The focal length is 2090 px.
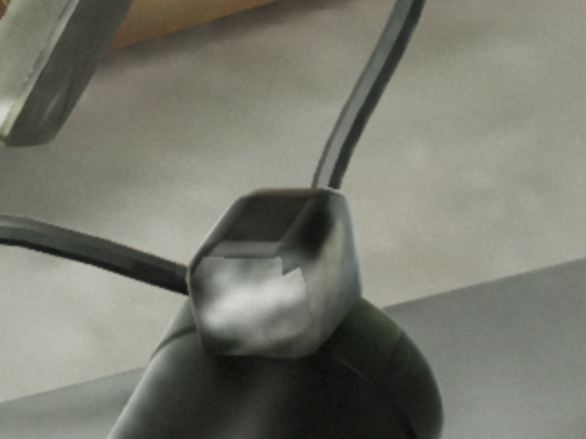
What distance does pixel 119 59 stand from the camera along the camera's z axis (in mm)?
1705

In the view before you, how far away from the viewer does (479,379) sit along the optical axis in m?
0.318

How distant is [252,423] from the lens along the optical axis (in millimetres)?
257

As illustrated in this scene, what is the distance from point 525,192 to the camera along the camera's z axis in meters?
1.594

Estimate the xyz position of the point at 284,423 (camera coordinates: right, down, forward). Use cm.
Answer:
(-0.1, 2.5, 25.8)

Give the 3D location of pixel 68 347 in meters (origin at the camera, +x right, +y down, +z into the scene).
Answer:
(-0.159, 0.090, 1.474)

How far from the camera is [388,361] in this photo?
0.887 feet

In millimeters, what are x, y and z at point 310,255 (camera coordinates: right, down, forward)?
(2, 5, 258)

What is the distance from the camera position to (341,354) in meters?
0.267

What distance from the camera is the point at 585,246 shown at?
1.552 m

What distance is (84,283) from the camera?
4.986ft

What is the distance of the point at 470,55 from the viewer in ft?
5.617
